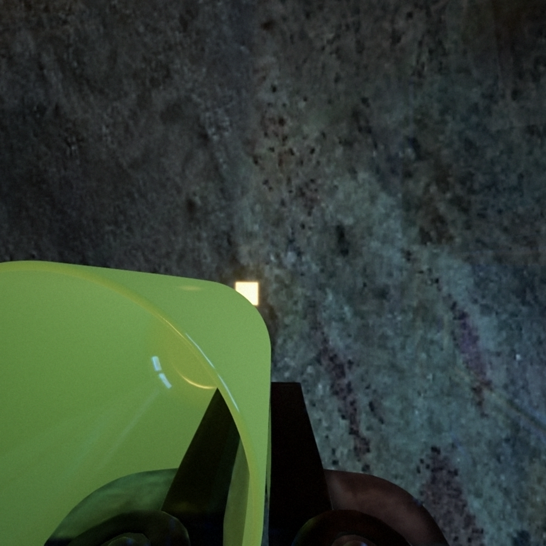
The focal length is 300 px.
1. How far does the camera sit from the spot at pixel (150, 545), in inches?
1.0 in
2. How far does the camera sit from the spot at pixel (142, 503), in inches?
1.4 in
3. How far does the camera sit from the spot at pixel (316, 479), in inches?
1.5 in
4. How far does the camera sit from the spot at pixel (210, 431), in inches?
1.9 in
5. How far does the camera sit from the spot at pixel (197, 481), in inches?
1.4 in
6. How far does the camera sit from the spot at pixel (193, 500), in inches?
1.3 in
